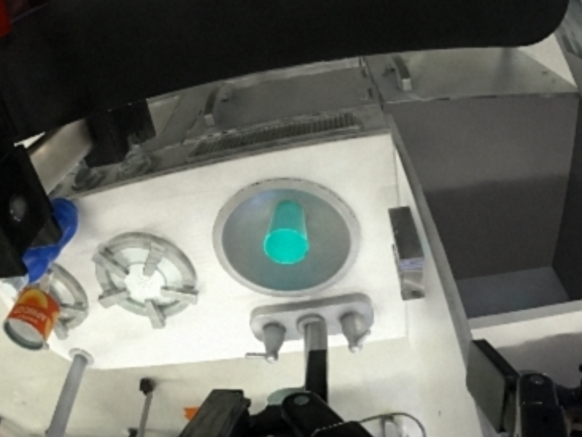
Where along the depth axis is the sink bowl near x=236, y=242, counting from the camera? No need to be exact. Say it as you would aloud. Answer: fifty-one centimetres
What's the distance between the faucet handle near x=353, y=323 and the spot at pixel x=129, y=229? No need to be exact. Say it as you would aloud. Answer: twenty-nine centimetres
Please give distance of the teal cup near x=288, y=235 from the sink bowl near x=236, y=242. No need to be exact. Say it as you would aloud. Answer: six centimetres
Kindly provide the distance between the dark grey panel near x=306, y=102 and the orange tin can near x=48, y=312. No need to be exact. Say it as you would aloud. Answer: forty-two centimetres
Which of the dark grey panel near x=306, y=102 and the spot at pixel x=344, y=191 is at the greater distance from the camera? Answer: the dark grey panel near x=306, y=102
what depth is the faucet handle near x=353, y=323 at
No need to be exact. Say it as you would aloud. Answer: fifty centimetres
